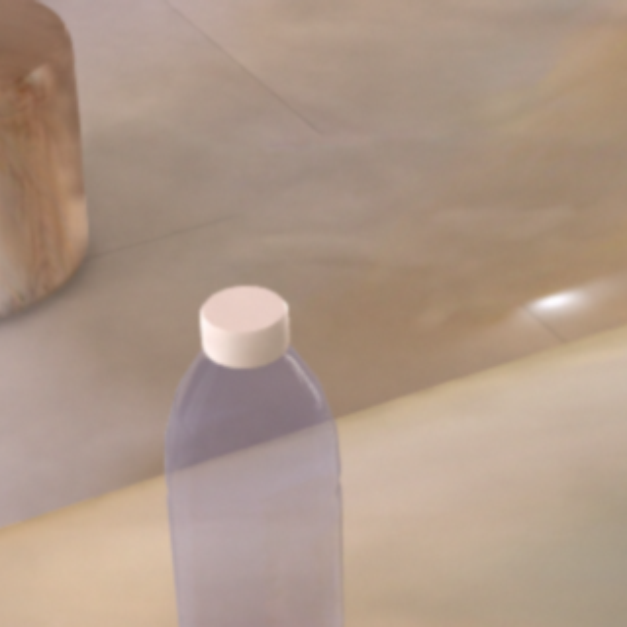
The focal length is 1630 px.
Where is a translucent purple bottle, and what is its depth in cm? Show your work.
Position in the image: (228, 420)
Opposite edges: (166, 487), (340, 484)
Size in the image = √((340 − 166)² + (487 − 484)²) = 174 px
True size ≈ 6.2 cm
Depth = focal length × true size / size in the image = 1630 × 6.2 / 174 = 58.1 cm
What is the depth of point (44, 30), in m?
1.725
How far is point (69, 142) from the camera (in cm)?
173.8
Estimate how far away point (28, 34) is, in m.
1.713
